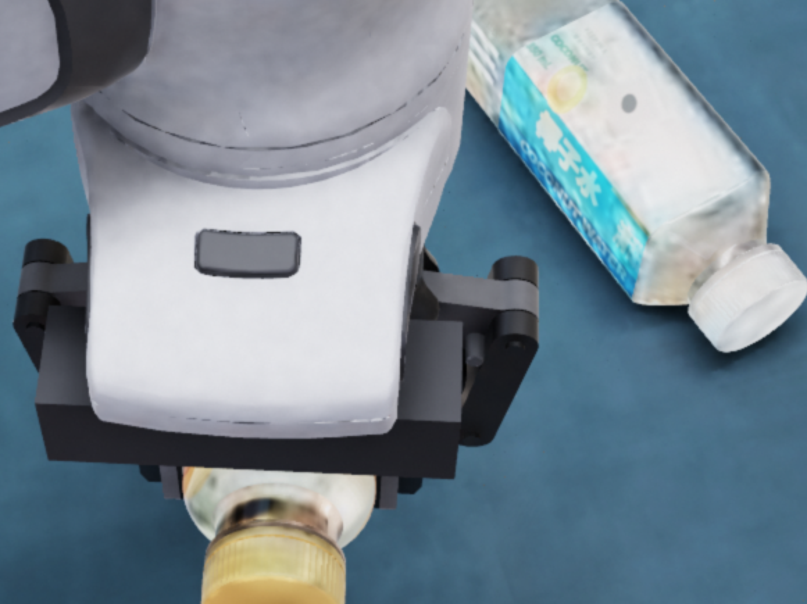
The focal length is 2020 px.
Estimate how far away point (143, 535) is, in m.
0.724
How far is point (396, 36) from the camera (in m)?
0.394
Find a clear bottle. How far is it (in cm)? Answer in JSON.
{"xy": [639, 136], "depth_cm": 72.6}
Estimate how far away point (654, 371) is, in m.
0.741
